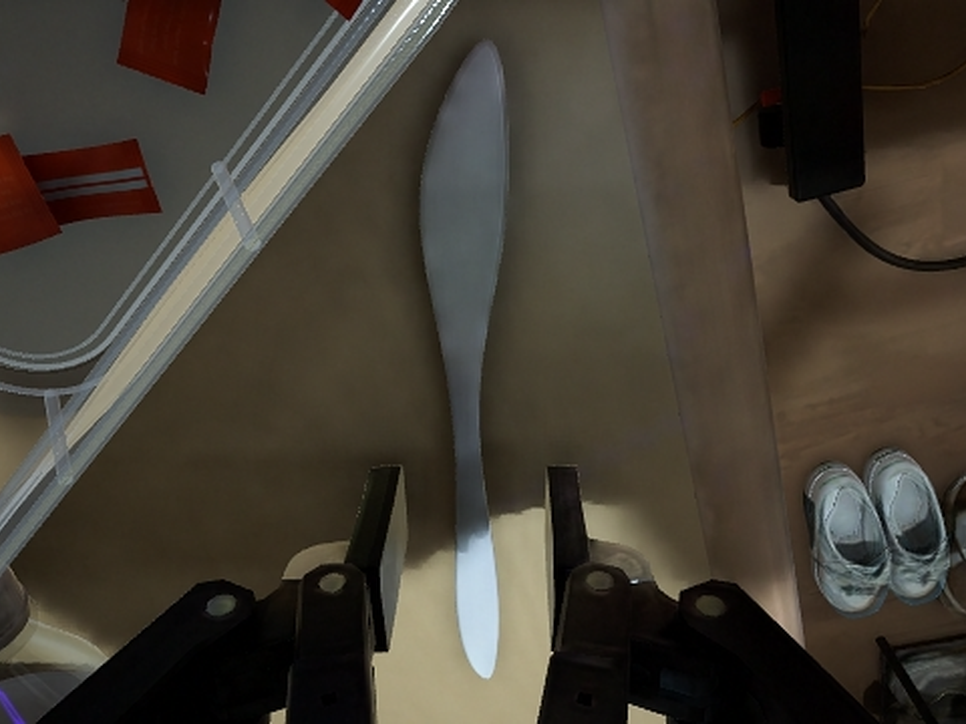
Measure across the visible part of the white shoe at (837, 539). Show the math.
Real size ~ 10.3 cm
Edges: (809, 543), (883, 534)
Size in pixels = sqrt((883 - 809)**2 + (543 - 534)**2) = 75 px
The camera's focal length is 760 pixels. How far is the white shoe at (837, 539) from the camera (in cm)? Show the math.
Depth = focal length * real size / size in pixels = 760 * 10.3 / 75 = 104.4 cm
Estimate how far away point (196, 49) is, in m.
0.146
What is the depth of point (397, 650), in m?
0.216
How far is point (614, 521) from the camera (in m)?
0.198
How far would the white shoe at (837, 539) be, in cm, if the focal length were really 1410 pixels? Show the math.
Depth = focal length * real size / size in pixels = 1410 * 10.3 / 75 = 193.6 cm
